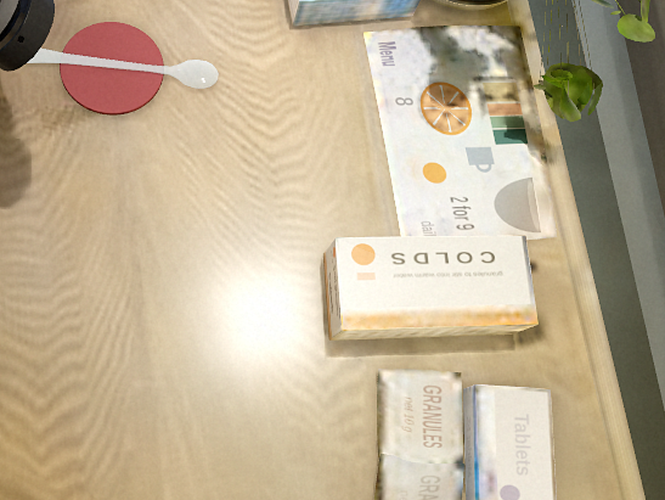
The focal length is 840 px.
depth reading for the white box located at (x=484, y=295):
67.6 cm.
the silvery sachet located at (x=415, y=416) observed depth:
68.5 cm.
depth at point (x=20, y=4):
50.5 cm.
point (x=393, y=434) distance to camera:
67.7 cm.
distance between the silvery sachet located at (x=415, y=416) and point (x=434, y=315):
8.7 cm.
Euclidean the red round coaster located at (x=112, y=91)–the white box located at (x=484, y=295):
35.6 cm.
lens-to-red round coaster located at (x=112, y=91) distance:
71.9 cm.
